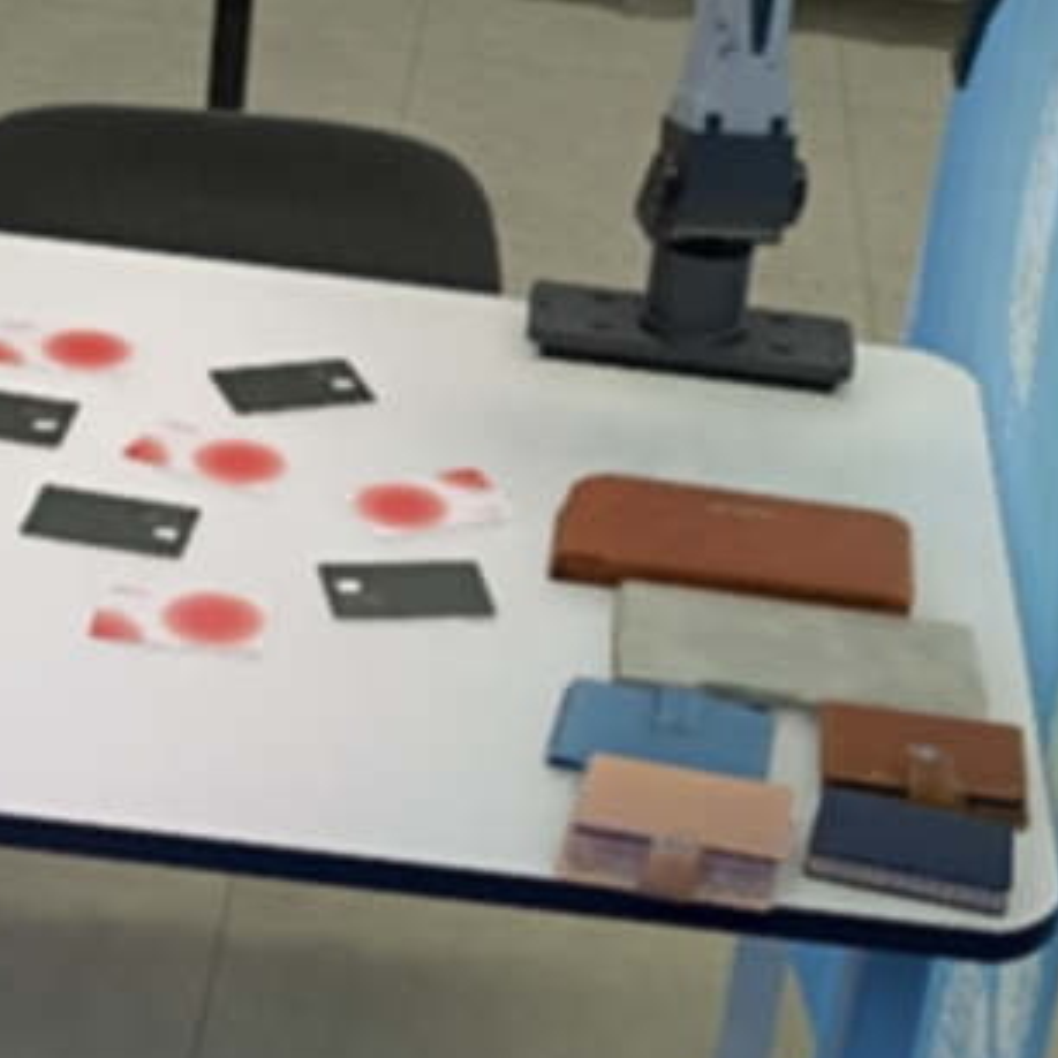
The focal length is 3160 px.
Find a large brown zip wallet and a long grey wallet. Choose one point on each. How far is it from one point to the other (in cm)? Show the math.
Large brown zip wallet: at (848, 568), depth ~ 168.5 cm
Long grey wallet: at (790, 669), depth ~ 159.9 cm
Offset across the image ~ 5.6 cm
Depth offset = 168.5 - 159.9 = 8.6 cm
Total distance = sqrt(offset across the image**2 + depth offset**2) = sqrt(5.6**2 + 8.6**2) = 10.3 cm
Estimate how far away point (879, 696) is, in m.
1.59
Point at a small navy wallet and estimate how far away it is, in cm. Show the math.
Position in the image: (983, 855)
Edges: (813, 830), (1012, 873)
Size in the image = sqrt((1012 - 813)**2 + (873 - 830)**2) = 204 px
True size ~ 9.4 cm
Depth = focal length * true size / size in the image = 3160 * 9.4 / 204 = 145.6 cm
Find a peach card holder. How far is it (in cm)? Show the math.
Position in the image: (693, 817)
Edges: (570, 815), (790, 853)
Size in the image = sqrt((790 - 570)**2 + (853 - 815)**2) = 223 px
True size ~ 10.1 cm
Depth = focal length * true size / size in the image = 3160 * 10.1 / 223 = 143.1 cm
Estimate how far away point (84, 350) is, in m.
1.83
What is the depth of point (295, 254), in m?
2.57
